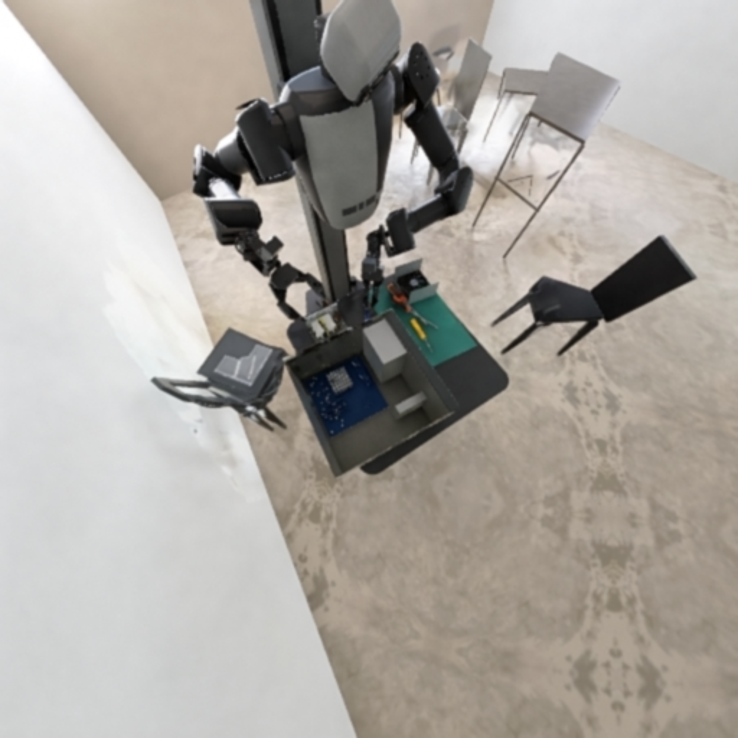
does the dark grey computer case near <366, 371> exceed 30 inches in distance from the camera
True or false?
True
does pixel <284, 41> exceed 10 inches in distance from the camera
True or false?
True
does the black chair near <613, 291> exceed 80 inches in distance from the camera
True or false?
False
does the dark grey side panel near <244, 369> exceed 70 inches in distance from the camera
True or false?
False
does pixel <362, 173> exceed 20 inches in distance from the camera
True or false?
True
